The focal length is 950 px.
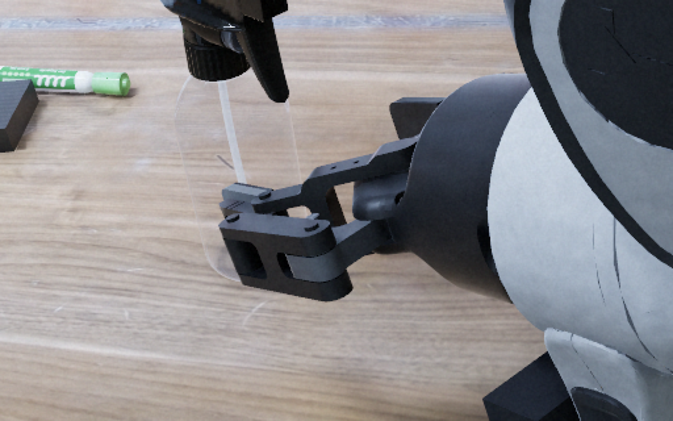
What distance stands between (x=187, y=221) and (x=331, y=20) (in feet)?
0.870

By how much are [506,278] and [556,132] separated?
3.84 inches

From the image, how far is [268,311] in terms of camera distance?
19.82 inches

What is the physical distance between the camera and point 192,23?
435 mm

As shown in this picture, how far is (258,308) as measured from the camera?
0.506 metres

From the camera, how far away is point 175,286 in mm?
527

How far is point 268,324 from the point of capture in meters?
0.495

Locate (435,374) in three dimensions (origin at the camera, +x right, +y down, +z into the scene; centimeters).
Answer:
(4.8, 7.9, 45.6)

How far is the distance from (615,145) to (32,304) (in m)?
0.429

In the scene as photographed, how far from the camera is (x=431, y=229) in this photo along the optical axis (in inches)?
11.66

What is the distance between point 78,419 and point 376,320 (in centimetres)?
15.5

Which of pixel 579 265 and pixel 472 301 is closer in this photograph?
pixel 579 265

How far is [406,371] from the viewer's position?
18.08 inches

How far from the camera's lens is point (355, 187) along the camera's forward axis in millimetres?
340

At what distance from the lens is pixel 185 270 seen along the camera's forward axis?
537 mm

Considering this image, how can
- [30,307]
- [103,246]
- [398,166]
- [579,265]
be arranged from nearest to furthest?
1. [579,265]
2. [398,166]
3. [30,307]
4. [103,246]

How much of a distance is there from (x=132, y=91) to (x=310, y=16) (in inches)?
6.44

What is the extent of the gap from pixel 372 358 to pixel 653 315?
0.845ft

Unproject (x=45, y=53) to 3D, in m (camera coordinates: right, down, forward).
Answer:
(-0.238, -0.128, 0.773)

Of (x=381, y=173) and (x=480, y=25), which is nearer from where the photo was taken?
(x=381, y=173)

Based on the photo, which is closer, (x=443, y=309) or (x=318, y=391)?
(x=318, y=391)

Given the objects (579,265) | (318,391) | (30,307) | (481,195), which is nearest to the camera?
(579,265)

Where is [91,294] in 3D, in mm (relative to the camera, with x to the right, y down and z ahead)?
(-137, 47, 530)
